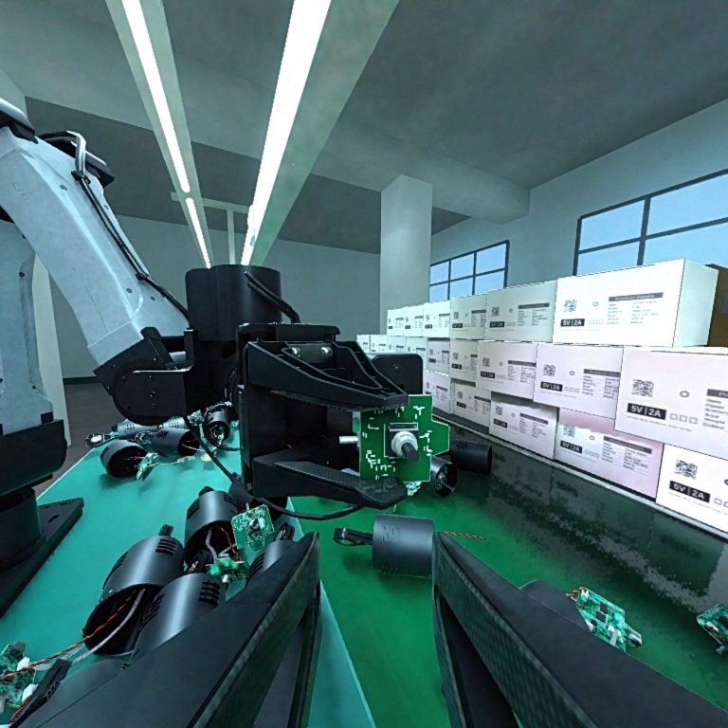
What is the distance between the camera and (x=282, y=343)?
0.473ft

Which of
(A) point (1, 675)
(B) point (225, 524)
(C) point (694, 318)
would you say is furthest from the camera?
(C) point (694, 318)

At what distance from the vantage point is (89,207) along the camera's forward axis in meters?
0.22

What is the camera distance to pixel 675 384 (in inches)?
13.05

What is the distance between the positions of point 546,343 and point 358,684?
549mm

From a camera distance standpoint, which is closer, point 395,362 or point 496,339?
point 395,362

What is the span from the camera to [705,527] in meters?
0.37

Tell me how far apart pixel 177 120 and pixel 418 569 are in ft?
3.91

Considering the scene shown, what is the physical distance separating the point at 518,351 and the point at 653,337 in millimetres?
207

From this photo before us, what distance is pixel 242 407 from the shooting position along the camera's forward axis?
0.15 metres

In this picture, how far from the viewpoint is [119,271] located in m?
0.22

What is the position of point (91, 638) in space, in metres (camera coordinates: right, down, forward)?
(-0.206, 0.208, 0.204)

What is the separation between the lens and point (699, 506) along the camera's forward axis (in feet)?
1.22

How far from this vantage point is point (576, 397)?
0.48 m

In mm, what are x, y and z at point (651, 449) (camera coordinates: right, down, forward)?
(452, 135, 423)

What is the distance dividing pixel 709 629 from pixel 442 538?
0.35 metres

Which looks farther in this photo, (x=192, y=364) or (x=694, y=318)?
(x=694, y=318)
